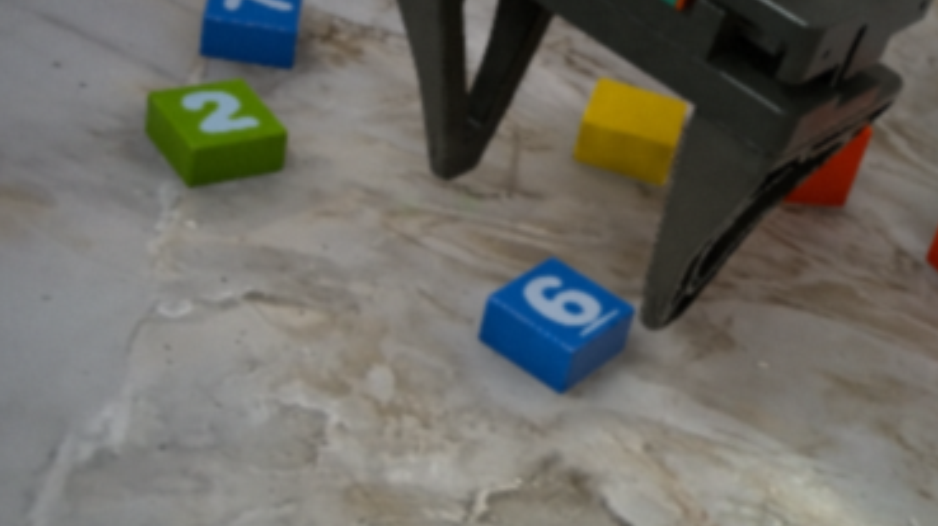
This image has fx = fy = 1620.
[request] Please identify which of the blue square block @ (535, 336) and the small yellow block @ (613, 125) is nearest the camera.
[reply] The blue square block
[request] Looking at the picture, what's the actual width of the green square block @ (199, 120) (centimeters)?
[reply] 3.5 cm
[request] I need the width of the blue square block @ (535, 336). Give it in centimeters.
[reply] 3.3 cm
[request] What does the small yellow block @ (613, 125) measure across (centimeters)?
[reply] 2.9 cm
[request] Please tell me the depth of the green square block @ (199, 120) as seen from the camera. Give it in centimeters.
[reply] 43.5 cm
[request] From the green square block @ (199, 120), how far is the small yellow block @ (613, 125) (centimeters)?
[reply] 12.0 cm
